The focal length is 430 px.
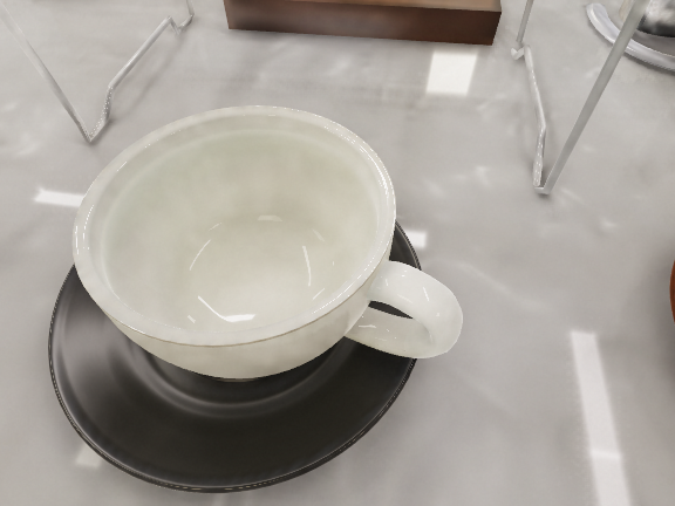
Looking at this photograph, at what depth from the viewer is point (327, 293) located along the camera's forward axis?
0.588 ft

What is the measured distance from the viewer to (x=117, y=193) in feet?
0.498

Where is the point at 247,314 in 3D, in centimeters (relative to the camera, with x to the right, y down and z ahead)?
(-3.8, 2.6, 17.7)

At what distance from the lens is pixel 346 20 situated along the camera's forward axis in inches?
13.40

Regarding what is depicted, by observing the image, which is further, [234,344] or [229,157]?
[229,157]

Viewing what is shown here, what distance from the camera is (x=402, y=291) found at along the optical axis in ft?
0.409

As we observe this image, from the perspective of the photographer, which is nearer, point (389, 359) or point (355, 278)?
point (355, 278)

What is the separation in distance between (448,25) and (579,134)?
0.179m

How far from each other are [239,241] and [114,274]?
6.1cm

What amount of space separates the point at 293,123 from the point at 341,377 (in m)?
0.102

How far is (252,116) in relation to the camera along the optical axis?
0.171m

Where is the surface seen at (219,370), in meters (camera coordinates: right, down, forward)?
(-0.035, 0.035, 0.124)

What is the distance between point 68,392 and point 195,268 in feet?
0.215

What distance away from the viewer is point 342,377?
0.544 ft

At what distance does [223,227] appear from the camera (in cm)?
19.7

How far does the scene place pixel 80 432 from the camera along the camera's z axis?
0.143 m

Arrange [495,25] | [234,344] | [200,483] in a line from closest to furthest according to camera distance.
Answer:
[234,344], [200,483], [495,25]
